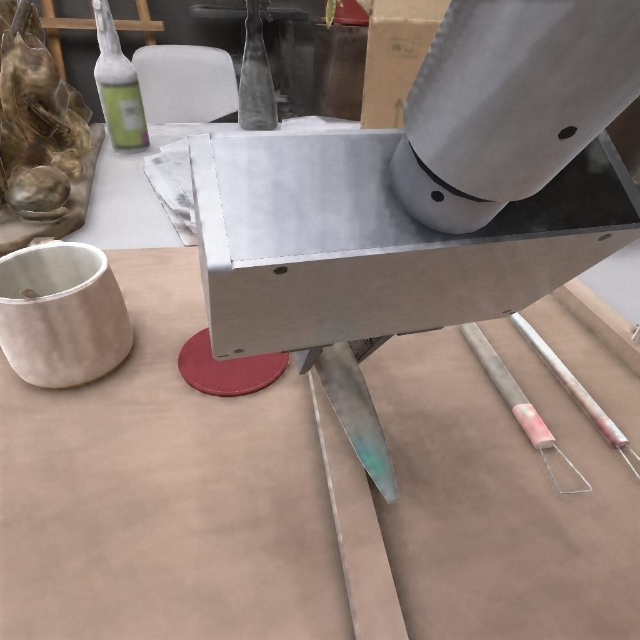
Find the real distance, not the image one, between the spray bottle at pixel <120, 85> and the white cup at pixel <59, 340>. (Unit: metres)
0.576
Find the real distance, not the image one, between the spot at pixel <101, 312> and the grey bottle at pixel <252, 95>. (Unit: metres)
0.714
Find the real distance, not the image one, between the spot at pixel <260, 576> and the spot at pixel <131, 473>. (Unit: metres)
0.103
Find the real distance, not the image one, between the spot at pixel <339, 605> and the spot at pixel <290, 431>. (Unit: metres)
0.110
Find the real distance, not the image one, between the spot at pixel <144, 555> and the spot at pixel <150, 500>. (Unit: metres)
0.032
